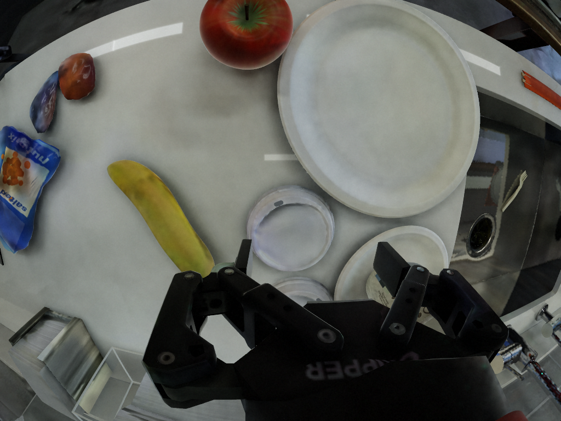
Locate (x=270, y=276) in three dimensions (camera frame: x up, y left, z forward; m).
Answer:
(-0.071, 0.011, 0.254)

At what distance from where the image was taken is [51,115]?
181 mm

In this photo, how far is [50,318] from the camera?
0.263 m

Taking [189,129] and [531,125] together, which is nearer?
[189,129]

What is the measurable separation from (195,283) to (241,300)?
2.3 cm

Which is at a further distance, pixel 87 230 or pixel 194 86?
pixel 87 230

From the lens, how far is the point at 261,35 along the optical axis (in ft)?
0.427

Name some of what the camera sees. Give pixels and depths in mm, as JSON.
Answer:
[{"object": "large white plate", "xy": [388, 101], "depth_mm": 202}, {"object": "white cup lid", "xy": [290, 234], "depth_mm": 222}, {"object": "metal holder", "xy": [70, 353], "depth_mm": 226}]

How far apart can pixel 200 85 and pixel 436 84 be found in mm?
243

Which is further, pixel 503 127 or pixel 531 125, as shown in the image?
pixel 503 127

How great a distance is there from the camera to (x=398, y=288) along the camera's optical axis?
12.5 cm

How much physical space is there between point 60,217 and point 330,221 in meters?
0.340

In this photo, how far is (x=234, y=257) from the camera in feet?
0.809

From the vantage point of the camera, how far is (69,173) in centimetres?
21.3

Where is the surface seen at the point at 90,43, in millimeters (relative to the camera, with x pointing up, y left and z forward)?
(196, 224, 172)

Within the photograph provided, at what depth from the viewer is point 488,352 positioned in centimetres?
6.1

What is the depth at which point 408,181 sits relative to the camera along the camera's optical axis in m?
0.224

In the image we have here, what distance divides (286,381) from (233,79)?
22.6 cm
